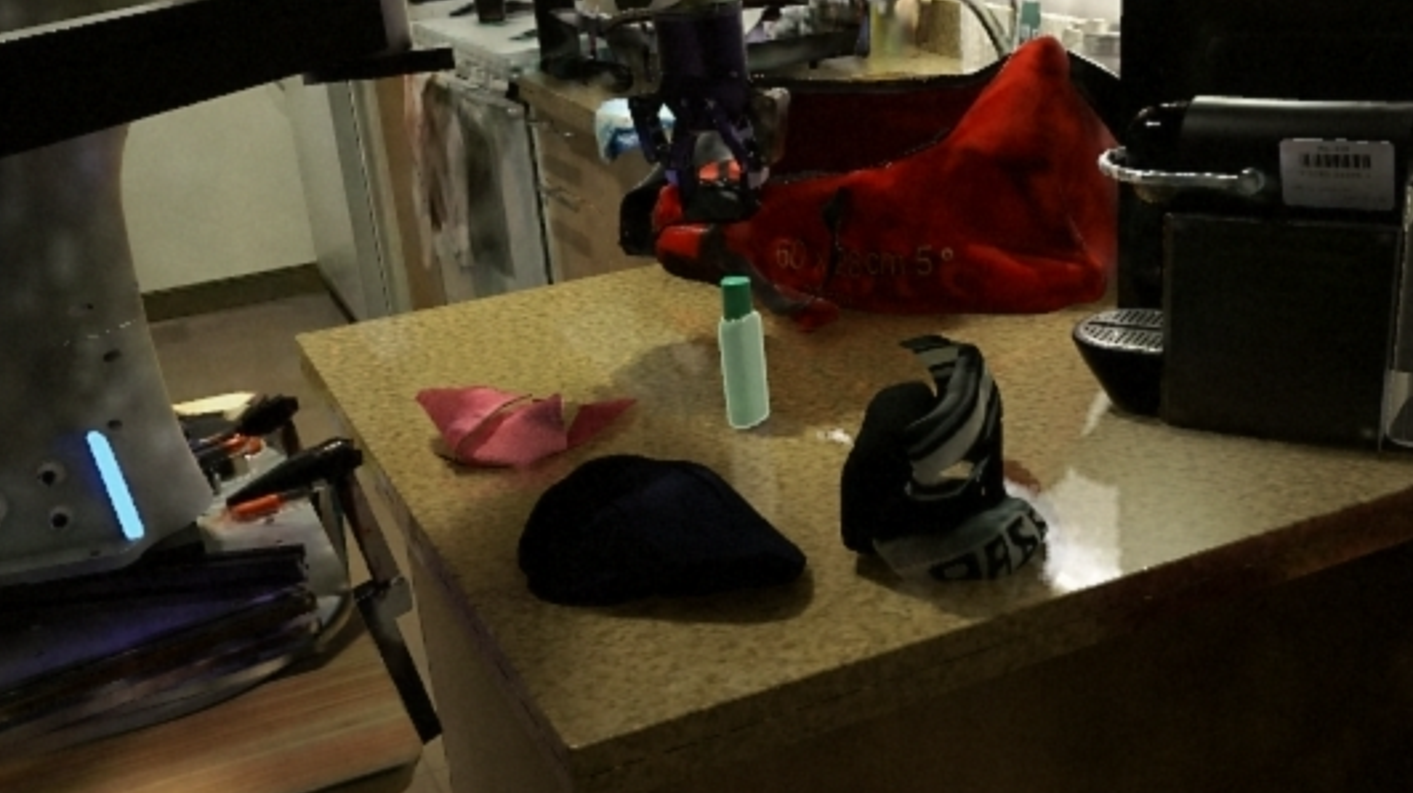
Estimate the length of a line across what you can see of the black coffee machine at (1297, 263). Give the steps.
Actual size ≈ 23.6 cm
Endpoints: (1277, 441), (1317, 101)
Size in pixels = sqrt((1317 - 1277)^2 + (441 - 101)^2) = 342 px
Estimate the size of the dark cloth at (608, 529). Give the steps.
Actual size ≈ 16.5 cm
Endpoints: (519, 540), (760, 513)
Size in pixels = sqrt((760 - 519)^2 + (540 - 513)^2) = 243 px
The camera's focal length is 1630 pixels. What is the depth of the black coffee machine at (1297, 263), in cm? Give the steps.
Depth = focal length * actual size / size in pixels = 1630 * 23.6 / 342 = 112.5 cm
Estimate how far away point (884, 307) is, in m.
1.491
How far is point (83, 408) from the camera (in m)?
1.033
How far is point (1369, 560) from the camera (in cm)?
149.4
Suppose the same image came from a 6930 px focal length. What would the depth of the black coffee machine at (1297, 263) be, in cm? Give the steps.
Depth = focal length * actual size / size in pixels = 6930 * 23.6 / 342 = 478.2 cm
